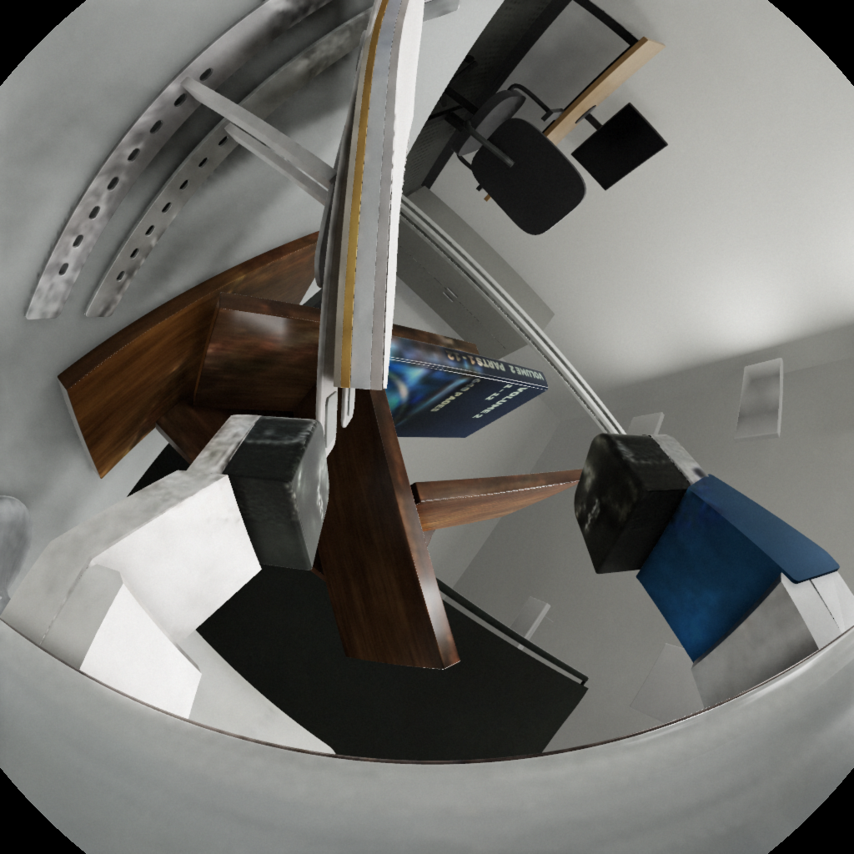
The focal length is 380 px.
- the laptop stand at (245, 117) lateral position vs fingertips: Left by 6 cm
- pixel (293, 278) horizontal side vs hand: Left
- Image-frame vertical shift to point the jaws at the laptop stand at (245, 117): Up
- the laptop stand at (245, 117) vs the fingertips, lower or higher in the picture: Higher
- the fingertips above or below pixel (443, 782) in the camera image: Above
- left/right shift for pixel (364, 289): Left by 2 cm
